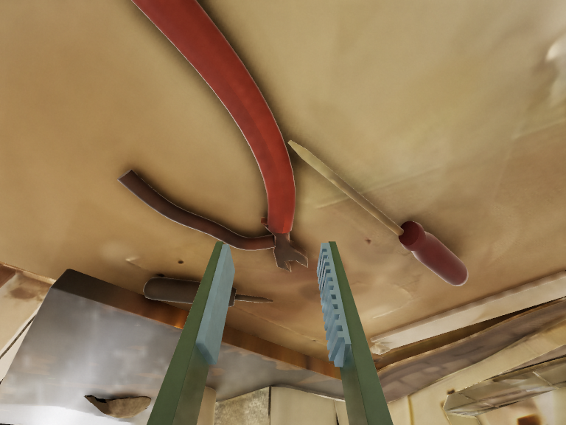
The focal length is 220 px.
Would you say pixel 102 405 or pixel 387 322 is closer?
pixel 387 322

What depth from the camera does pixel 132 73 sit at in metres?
0.112

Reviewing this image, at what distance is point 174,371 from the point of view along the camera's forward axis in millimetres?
69

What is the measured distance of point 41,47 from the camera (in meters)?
0.105

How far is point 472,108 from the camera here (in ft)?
0.403

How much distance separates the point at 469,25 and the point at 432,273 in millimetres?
202

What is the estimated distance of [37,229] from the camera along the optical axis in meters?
0.181

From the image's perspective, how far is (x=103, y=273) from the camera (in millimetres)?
221

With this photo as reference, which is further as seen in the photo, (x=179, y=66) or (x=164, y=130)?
(x=164, y=130)

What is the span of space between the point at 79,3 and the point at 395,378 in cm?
52.3

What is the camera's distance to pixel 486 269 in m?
0.219

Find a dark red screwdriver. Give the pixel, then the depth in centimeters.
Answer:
(432,251), 16.8 centimeters

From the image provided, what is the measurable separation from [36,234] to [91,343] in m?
0.140

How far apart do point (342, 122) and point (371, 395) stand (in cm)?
12.3

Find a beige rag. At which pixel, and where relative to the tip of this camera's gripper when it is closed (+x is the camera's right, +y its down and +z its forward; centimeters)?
[130,409], offset (-26.8, 32.5, 27.4)

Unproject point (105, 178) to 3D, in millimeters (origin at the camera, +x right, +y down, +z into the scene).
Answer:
(-122, -23, 151)

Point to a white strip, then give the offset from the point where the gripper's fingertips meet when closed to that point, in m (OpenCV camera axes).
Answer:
(508,302), offset (0.257, 0.076, 0.130)

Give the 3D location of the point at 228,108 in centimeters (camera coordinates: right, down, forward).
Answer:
(-2.8, -5.4, 11.3)

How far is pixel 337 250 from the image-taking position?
10.6 cm
